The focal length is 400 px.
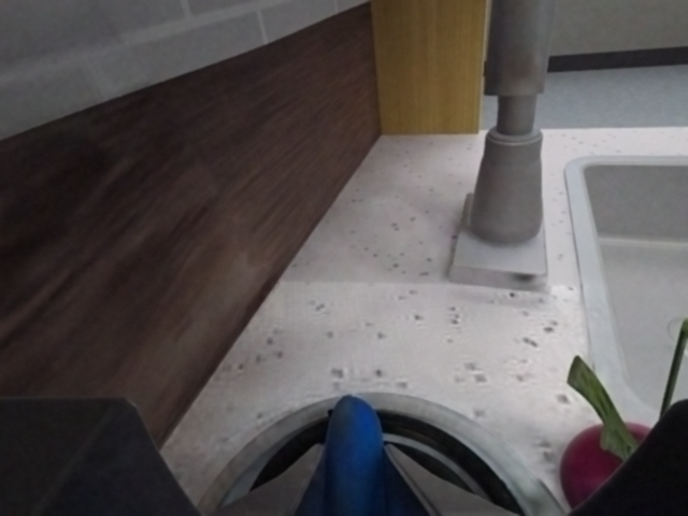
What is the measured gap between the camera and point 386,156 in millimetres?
403

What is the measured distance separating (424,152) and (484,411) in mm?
285

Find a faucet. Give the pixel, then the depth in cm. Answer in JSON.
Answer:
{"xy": [516, 34], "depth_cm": 11.9}

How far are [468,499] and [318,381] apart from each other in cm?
13.3

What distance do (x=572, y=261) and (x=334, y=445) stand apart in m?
0.19

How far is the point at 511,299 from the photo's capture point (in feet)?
0.72

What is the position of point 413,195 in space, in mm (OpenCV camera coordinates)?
(57, -52, 331)

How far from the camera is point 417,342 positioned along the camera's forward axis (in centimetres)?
20.5

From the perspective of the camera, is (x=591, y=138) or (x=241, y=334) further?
(x=591, y=138)

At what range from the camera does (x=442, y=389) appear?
0.595ft

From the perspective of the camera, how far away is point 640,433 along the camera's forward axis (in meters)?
0.14

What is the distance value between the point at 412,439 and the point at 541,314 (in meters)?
0.10

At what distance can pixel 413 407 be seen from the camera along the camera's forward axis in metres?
0.16

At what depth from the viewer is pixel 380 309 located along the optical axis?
229 millimetres

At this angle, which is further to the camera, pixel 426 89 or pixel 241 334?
pixel 426 89

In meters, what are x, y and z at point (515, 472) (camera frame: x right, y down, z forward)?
(0.059, 0.074, 0.138)

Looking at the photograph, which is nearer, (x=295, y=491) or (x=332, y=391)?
(x=295, y=491)

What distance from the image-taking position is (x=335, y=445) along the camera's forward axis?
12.2 centimetres
